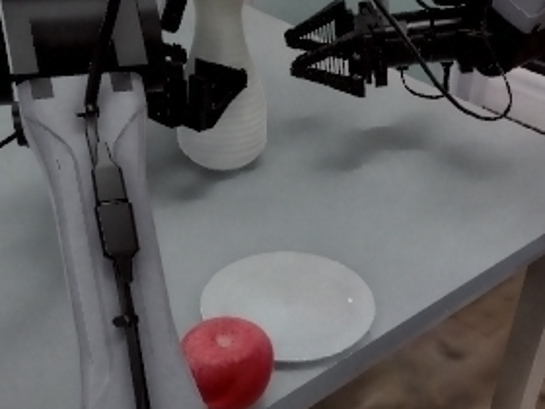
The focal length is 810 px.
- what is distance of the white plate seen at <318, 295> to the camera
(in mm) Tell me briefly.
- In camera coordinates, the white plate seen at <318, 295> has a depth of 739mm.
- distance from camera to point <294, 117>? (in mm) Tell me briefly.
- The depth of point <294, 117> is 1059mm.
- Depth check: which is nearer the camera, point <86, 26> or point <444, 386>? Tell me briefly.
- Comparing how far point <86, 26> and point <444, 386> are from the camera, the nearer is point <86, 26>.
- Between point <187, 119> and point <28, 376>, which is nearer the lens? Tell me briefly.
- Of point <28, 376> and point <187, 119>, the lower depth value goes to point <28, 376>.
- Length of the straight line joining point <304, 283> and the white plate seen at <318, 295>? (in mm) Tell me briefly.
- As the crow flies, point <304, 283> to the white plate seen at <318, 295> is 21mm.
- What's the camera's distance to point <450, 246>? (in mm) Tell me briefly.
- Point <450, 246> sits 816mm from the camera.
- Does point <304, 283> lie beyond 1500mm of the camera?
- No.
